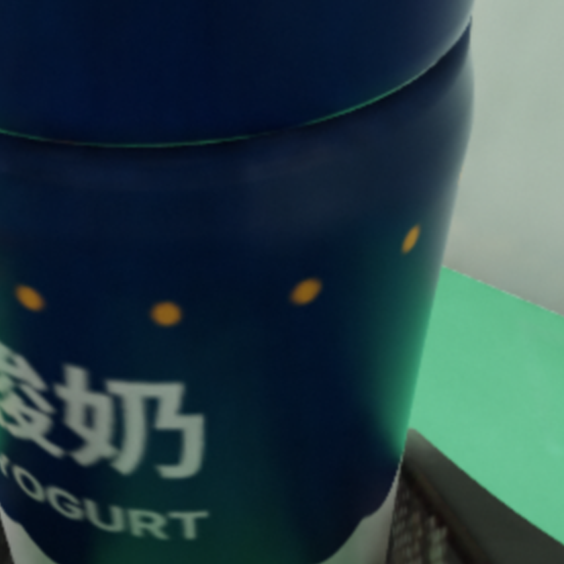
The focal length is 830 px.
Point (522, 536) and point (240, 444): which one is nearer to the camera?
point (240, 444)
Which one is deeper in the image, point (428, 307) or point (31, 139)?
point (428, 307)
So how far away from us is point (556, 391) in this picture?
232 millimeters
Point (217, 291): more than 34 millimeters from the lens or not?
yes
distance from camera to point (199, 45)?
41 millimeters
